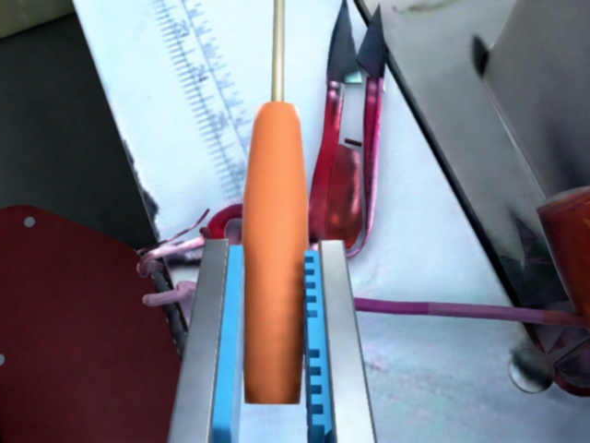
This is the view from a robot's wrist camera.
**Question:** What distance separates the orange screwdriver at pixel (269, 186) from the camera (metres)? Roughly is fine. Answer in JSON.
**Answer:** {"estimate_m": 0.14}

**Question:** Quick one: depth of the red thread snips at pixel (326, 217) (metres)? Roughly is fine. Answer in JSON.
**Answer:** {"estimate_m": 0.24}

**Question:** Of the surface at (191, 16) and the purple cord at pixel (501, 311), which is a longer way from the camera? Answer in JSON.
**Answer:** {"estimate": "surface at (191, 16)"}

**Question:** From the surface at (272, 365), how far is the orange screwdriver at pixel (269, 186) (metres)? Roughly is fine. Answer in JSON.
**Answer:** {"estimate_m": 0.04}

**Question:** Need depth of the surface at (16, 92) from the camera. Report lengths in metres. Roughly is fine. Answer in JSON.
**Answer:** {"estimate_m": 1.08}

**Question:** Less than 0.3m from the camera: is that where the surface at (413, 274) is? Answer in JSON.
**Answer:** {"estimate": true}

